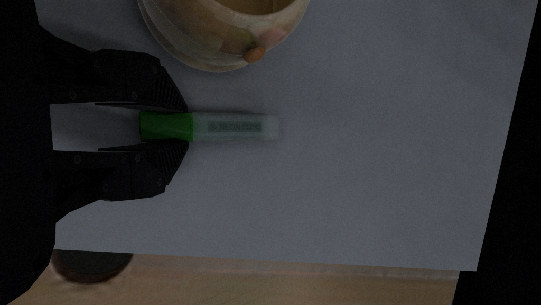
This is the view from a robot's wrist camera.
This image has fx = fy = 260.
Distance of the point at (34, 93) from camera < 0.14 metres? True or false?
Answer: true
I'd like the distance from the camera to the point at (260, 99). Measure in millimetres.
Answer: 248
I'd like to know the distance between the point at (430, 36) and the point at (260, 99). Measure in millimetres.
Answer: 259
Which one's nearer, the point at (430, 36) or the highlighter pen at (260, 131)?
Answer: highlighter pen at (260, 131)
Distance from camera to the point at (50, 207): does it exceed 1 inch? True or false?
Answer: true
